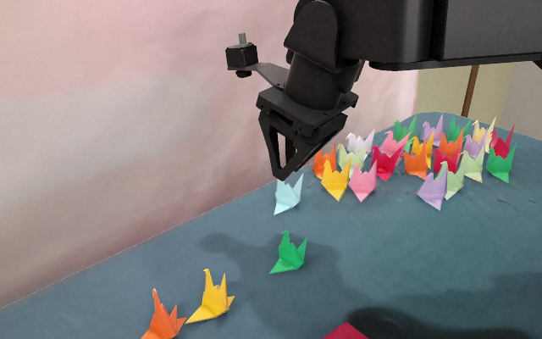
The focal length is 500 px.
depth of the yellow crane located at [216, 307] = 46.8 centimeters
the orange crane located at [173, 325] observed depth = 43.4 centimeters
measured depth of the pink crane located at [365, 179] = 67.1 centimeters
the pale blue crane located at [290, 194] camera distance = 63.8 centimeters
